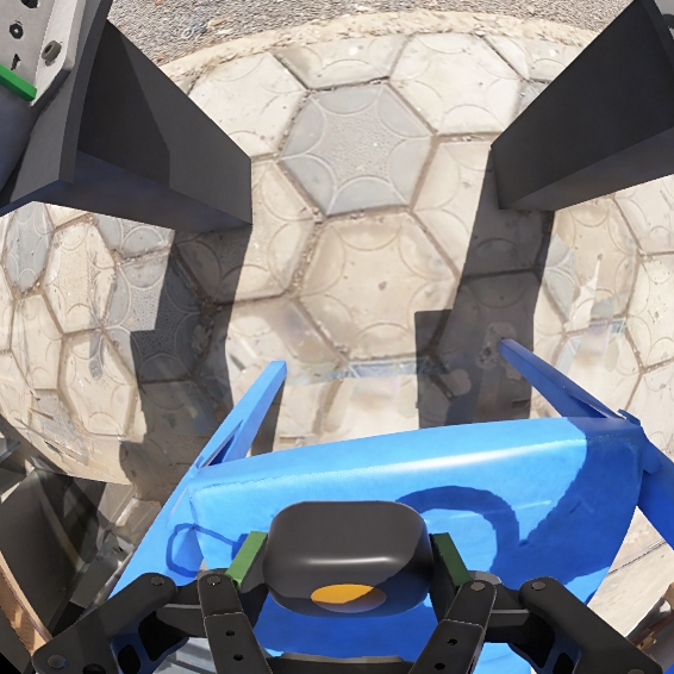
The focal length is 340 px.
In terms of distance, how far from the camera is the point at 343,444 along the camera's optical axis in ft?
0.890

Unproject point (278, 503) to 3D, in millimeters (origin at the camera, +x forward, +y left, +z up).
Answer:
(247, 48, -131)

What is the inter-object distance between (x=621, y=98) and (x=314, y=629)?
63.9 cm

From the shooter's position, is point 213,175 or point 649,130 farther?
point 213,175

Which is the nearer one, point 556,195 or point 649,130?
point 649,130

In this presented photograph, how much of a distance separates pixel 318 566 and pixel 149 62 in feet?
1.404

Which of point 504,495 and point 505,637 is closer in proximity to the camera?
point 505,637

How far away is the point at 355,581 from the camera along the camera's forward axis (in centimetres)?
10.2

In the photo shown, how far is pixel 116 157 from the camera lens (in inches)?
8.88

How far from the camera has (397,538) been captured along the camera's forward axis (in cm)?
10.8

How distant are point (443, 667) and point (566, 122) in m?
0.491

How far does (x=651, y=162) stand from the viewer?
22.4cm

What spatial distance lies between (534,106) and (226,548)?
653mm

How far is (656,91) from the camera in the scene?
141 millimetres

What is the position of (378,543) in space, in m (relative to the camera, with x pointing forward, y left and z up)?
(0.106, -0.013, -0.073)

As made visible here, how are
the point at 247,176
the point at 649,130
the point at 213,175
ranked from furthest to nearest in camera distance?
1. the point at 247,176
2. the point at 213,175
3. the point at 649,130

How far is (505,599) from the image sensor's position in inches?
2.99

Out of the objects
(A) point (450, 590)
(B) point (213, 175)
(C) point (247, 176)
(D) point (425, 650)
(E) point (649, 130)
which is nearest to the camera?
(D) point (425, 650)

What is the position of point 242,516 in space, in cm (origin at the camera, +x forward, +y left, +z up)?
(25.1, 7.9, -14.8)

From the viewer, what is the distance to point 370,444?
0.864 feet

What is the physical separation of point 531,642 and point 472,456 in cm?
17.8

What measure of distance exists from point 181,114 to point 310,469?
41.0 centimetres

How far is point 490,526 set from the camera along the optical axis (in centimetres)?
24.2
